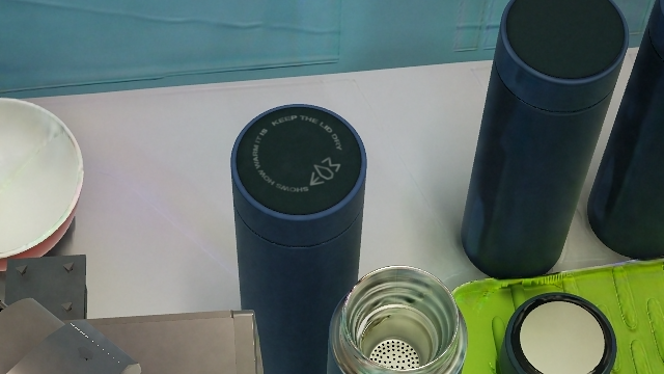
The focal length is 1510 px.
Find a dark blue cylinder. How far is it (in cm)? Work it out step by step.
Position in the image: (277, 198)
Endpoints: (298, 103), (298, 246)
Size in pixels = 246 − 103 = 143 px
Physical size ≈ 6.8 cm
Distance = focal length × physical size / size in pixels = 1510 × 6.8 / 143 = 71.8 cm
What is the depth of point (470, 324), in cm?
89.6
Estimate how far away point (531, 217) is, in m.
0.840
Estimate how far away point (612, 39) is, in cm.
73.7
